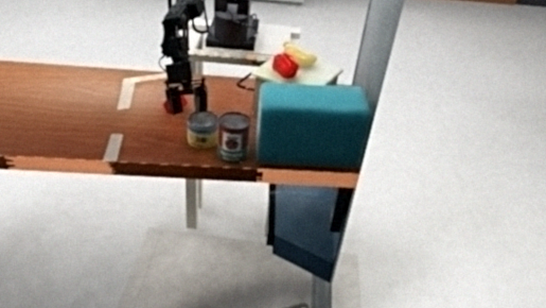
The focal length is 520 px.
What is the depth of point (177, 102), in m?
1.042
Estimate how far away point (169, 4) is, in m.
1.485
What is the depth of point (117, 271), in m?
1.820
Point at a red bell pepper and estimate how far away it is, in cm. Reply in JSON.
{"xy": [285, 61], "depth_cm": 110.9}
